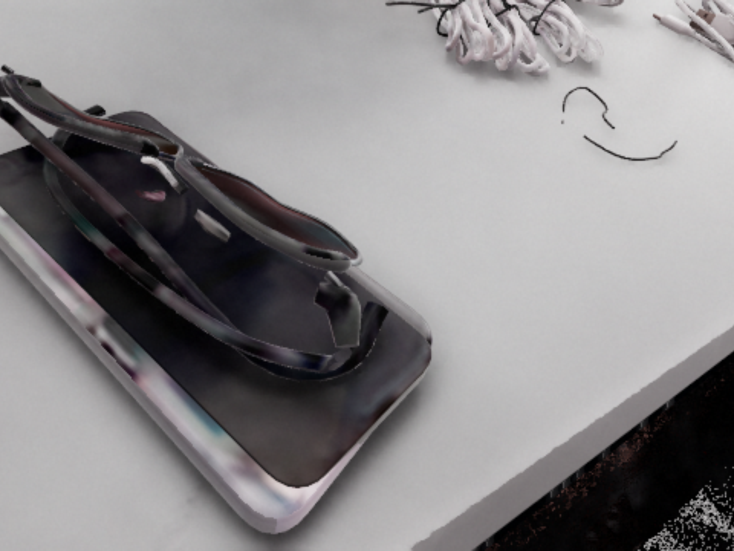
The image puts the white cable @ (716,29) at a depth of 0.394 m.
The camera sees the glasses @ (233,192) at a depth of 0.151 m.
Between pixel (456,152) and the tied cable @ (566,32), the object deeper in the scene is the tied cable @ (566,32).
